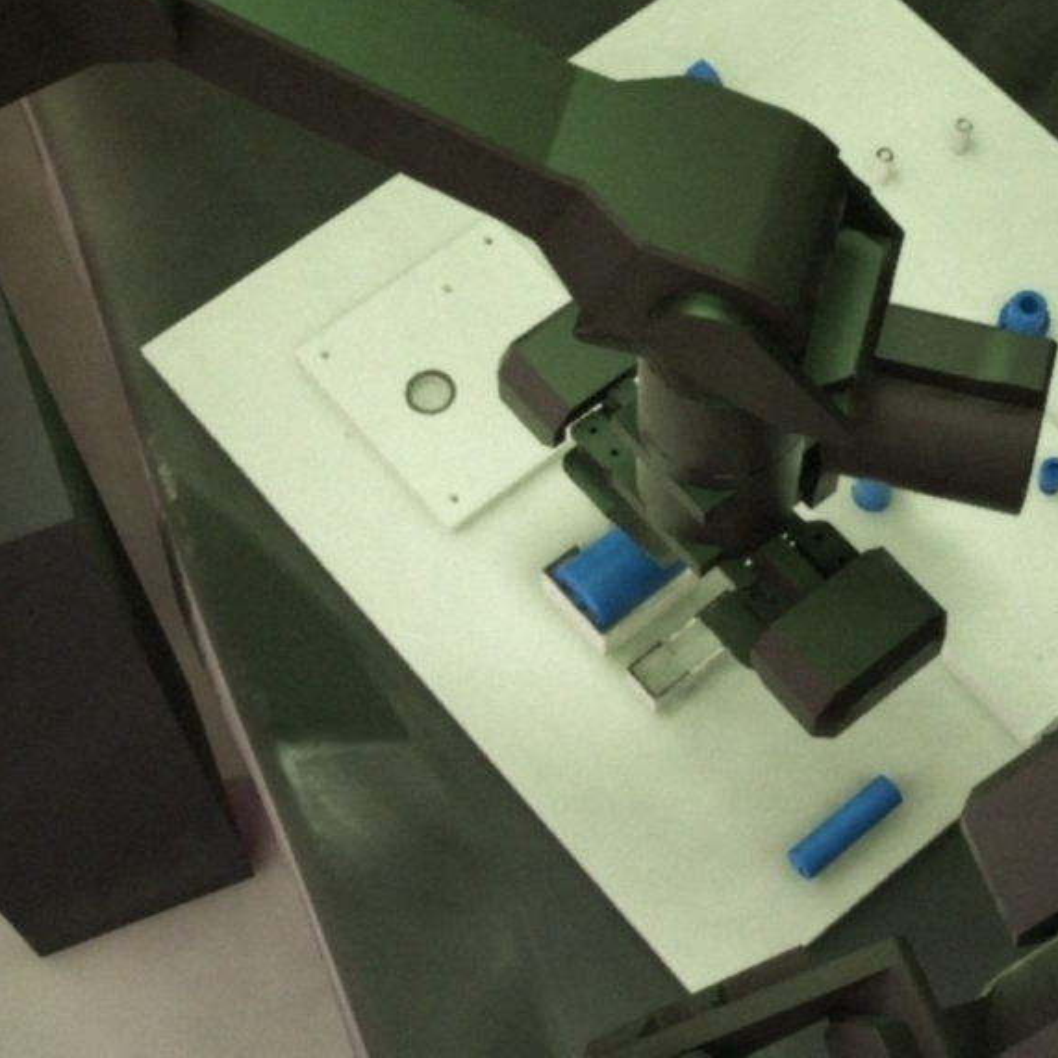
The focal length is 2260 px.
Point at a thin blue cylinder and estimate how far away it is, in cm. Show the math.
Position in the image: (871, 805)
Opposite edges: (795, 869), (894, 784)
Span in the image = √((894 - 795)² + (869 - 784)²) = 130 px
Actual span ≈ 5.2 cm
Depth = focal length × actual span / span in the image = 2260 × 5.2 / 130 = 90.4 cm
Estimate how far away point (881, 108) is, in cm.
104.2
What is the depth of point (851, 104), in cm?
104.3
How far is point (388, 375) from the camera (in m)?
0.972
